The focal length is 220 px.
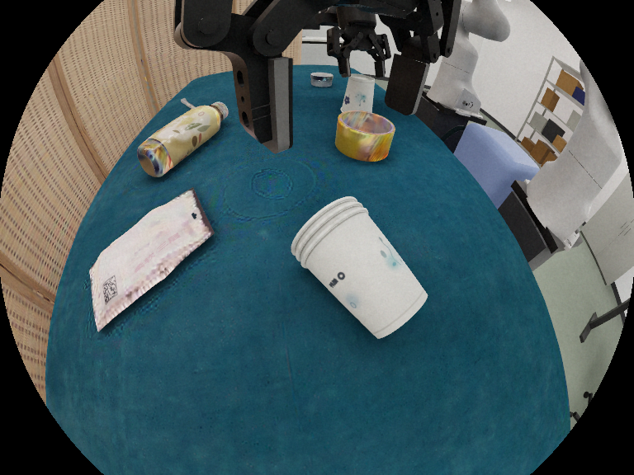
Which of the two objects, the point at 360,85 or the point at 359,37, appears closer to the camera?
the point at 359,37

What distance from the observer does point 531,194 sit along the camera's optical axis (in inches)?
11.05

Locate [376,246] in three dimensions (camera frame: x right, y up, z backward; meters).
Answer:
(0.041, -0.007, -0.149)

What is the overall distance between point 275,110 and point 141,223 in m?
0.245

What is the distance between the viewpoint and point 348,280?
5.79 inches

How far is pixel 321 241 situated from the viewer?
0.503ft

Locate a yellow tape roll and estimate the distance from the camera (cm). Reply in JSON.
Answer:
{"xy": [361, 139], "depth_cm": 28.4}

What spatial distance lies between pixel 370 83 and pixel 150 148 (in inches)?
15.91

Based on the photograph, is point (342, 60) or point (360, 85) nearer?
point (342, 60)

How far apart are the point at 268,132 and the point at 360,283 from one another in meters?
0.110

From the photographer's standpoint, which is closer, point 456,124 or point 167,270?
point 167,270

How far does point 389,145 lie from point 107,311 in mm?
424

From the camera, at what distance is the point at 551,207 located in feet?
0.764

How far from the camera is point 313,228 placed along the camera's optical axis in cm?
15.4

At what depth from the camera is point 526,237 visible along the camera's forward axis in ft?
0.963

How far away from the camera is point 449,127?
1.885 ft

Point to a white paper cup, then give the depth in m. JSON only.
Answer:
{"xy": [390, 282], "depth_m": 0.140}

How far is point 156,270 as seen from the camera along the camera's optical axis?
0.178 meters

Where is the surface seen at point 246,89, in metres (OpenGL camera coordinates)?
(-0.023, 0.047, -0.057)

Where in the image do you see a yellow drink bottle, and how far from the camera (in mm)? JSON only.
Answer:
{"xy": [186, 138], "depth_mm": 281}
